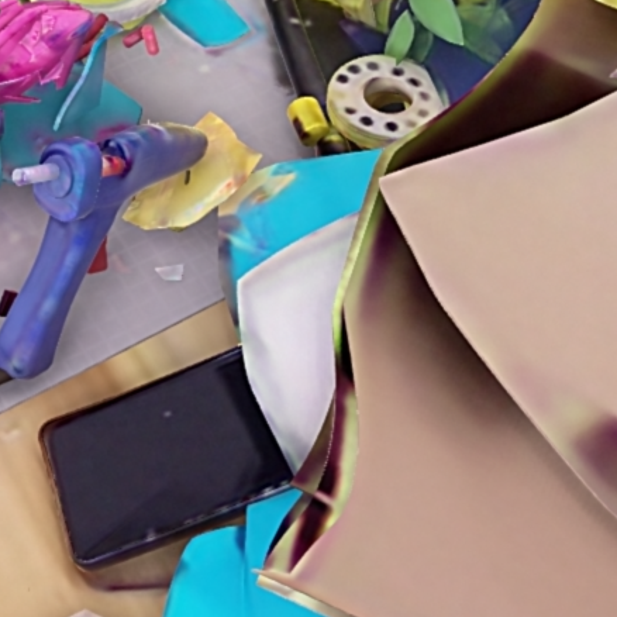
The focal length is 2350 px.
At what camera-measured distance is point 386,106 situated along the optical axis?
1.08 meters

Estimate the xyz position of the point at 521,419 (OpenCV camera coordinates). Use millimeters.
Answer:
(76, 39, 830)

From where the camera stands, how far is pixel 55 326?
995mm

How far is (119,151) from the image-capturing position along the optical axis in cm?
99.1

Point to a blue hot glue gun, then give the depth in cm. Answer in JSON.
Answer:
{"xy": [26, 347], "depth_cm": 98.9}

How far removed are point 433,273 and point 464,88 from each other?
0.25 metres

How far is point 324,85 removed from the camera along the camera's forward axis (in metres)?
1.08

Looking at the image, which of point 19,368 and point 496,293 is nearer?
point 496,293

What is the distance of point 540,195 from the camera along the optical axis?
0.84 m

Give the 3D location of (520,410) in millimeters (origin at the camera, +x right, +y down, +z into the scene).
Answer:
(75, 36, 831)

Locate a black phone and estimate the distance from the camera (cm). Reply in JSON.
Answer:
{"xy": [193, 465], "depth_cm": 95.0}

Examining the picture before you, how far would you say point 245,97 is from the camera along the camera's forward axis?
1097 millimetres

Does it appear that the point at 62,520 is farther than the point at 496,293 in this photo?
Yes

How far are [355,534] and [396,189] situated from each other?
124 mm

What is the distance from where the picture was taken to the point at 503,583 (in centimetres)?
81.0

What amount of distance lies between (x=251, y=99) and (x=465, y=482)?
328mm

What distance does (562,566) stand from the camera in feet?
2.67

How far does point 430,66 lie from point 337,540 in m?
0.33
